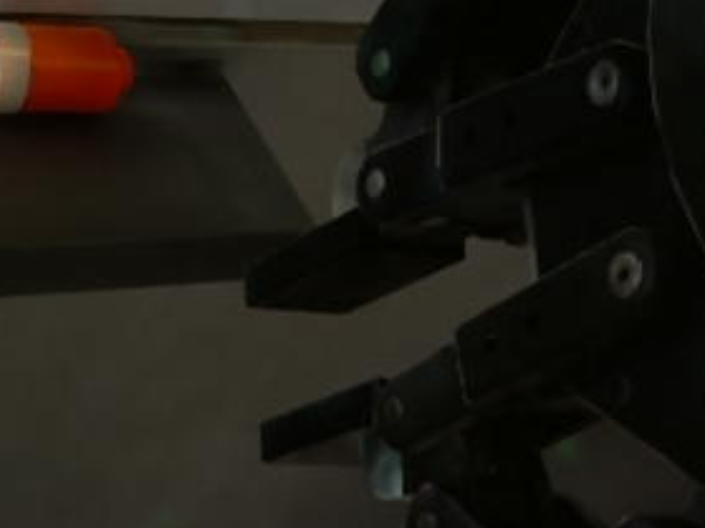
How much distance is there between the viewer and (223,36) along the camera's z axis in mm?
517

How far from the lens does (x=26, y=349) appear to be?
0.59 metres

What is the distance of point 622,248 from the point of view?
0.24 meters

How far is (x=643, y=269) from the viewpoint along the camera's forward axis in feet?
0.78

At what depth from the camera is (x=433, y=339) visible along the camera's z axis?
2.305ft

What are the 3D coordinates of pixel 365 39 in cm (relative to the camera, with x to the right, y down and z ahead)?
(0.2, -3.5, 29.7)

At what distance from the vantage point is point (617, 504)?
921mm

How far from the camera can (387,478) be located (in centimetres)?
29.2

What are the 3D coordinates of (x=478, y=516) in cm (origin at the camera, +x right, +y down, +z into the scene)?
(1.8, 3.6, 26.7)

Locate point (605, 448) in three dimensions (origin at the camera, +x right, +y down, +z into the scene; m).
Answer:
(0.117, 0.085, 0.858)

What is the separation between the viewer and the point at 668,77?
207 millimetres

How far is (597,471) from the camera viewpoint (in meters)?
0.88
